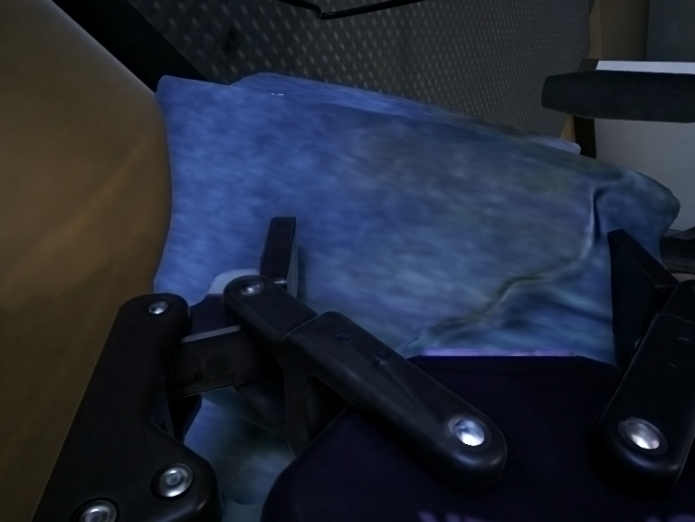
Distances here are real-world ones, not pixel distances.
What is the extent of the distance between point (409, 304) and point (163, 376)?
7.7 cm

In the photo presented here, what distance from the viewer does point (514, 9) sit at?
1.628m

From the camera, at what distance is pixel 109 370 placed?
9.2 cm

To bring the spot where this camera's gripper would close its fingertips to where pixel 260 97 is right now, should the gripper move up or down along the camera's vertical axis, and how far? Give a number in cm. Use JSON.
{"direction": "up", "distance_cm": 4.6}

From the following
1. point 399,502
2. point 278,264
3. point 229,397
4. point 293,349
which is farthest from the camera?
point 229,397

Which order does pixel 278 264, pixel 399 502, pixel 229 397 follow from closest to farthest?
pixel 399 502
pixel 278 264
pixel 229 397

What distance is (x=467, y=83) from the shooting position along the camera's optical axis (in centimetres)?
145.2

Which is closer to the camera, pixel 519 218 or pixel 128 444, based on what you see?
pixel 128 444

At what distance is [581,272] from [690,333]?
0.164 feet

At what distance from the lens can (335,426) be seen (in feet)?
0.281

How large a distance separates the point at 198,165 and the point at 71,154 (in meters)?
0.046

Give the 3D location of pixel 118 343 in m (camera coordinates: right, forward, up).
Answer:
(-0.042, 0.098, -0.015)

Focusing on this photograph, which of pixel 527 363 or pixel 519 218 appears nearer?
pixel 527 363

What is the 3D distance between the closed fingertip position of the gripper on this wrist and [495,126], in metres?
0.059

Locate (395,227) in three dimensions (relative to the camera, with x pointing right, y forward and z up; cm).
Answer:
(1.4, 15.9, 1.0)

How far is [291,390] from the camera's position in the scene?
3.97 inches

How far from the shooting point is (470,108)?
1.504 m

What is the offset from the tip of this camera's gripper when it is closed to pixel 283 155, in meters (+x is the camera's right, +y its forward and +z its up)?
(-0.050, 0.003, 0.024)

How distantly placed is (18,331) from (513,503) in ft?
0.416

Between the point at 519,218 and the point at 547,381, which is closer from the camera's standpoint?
the point at 547,381

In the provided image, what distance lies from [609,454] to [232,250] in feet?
0.421

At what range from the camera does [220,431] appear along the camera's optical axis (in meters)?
0.168

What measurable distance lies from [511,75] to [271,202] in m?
1.759

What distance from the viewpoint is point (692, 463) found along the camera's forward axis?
79mm

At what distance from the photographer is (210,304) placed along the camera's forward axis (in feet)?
0.391

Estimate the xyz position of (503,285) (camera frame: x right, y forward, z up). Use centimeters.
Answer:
(4.3, 14.6, -0.7)

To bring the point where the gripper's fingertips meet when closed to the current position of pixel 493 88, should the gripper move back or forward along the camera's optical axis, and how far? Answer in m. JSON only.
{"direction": "forward", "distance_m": 1.451}
